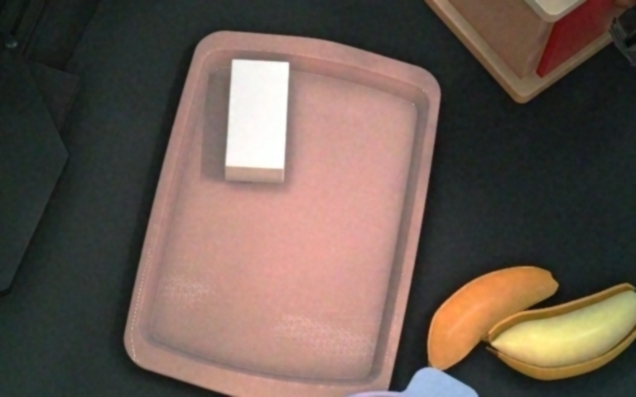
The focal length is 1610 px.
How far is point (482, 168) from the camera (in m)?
0.95
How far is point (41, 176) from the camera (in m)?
0.90
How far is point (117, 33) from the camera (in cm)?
97.5
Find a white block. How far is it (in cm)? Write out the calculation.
Location: (243, 163)
Edges: (253, 181), (260, 60)
Apparent size = √((260 - 253)² + (181 - 60)²) = 121 px
Actual size ≈ 7.2 cm
Distance from the camera = focal length · actual size / apparent size = 1610 · 7.2 / 121 = 95.8 cm
